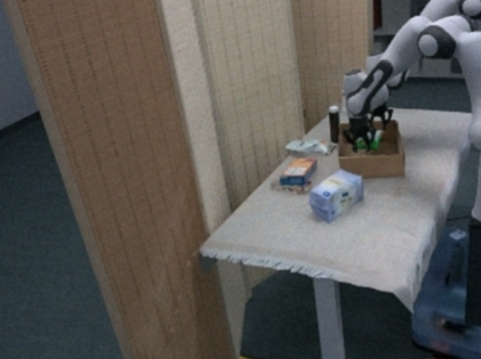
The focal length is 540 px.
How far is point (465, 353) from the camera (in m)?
2.065
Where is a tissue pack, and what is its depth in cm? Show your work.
Pixel: (331, 198)
Edge pixels: (313, 211), (362, 176)
Span in the image = sqrt((362 - 313)^2 + (211 - 176)^2) = 60 px
Actual span ≈ 23.0 cm
Distance = focal length * actual span / span in the image = 540 * 23.0 / 60 = 207.0 cm
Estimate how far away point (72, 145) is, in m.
1.361
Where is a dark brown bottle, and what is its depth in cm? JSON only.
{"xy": [335, 117], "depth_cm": 244.9}
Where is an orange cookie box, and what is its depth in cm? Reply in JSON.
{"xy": [300, 172], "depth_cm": 215.9}
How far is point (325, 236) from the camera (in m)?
1.842
